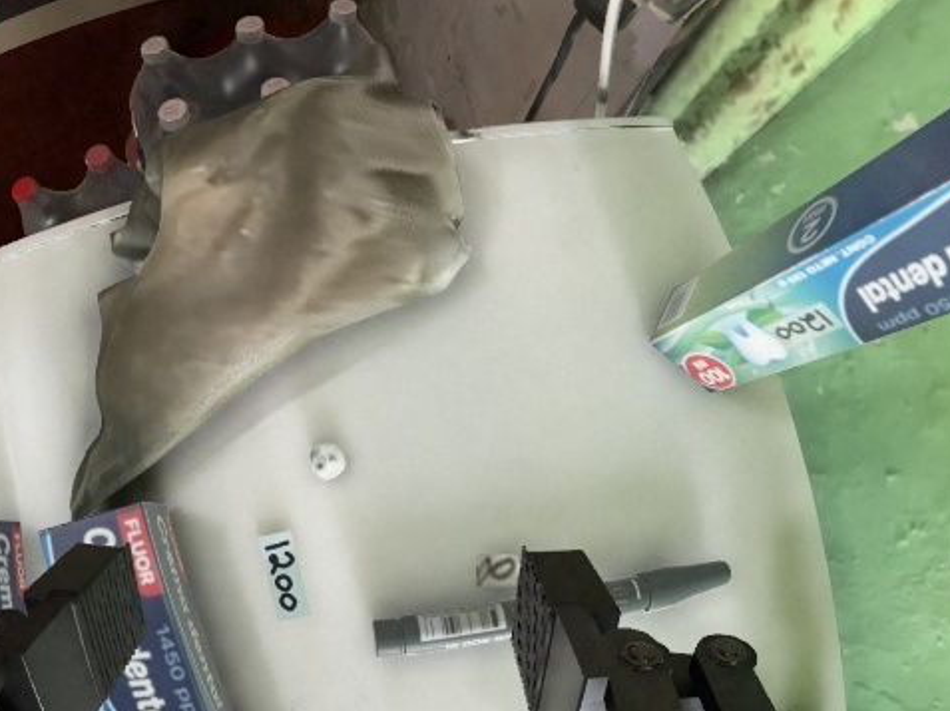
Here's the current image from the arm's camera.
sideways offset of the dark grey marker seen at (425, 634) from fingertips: right: 0.020 m
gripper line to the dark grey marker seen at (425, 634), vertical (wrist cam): down: 0.077 m
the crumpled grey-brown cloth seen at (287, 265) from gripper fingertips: 0.123 m
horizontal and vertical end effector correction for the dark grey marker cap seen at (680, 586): right: 0.123 m and down: 0.072 m
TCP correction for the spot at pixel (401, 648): right: 0.012 m and down: 0.082 m
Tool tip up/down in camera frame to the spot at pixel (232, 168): up
